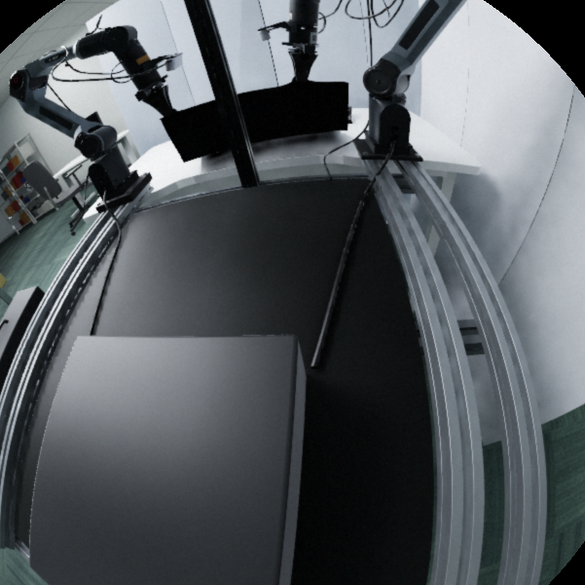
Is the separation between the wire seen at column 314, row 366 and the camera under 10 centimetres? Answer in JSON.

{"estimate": false}

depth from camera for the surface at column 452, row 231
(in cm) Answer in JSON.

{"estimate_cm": 29.3}

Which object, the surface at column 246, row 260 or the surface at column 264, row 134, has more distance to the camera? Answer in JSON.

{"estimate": "surface at column 264, row 134"}

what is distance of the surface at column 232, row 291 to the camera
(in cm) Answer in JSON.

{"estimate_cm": 30.4}

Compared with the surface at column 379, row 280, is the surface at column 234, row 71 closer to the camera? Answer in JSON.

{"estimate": false}

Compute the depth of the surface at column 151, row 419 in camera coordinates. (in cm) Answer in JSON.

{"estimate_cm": 14.6}

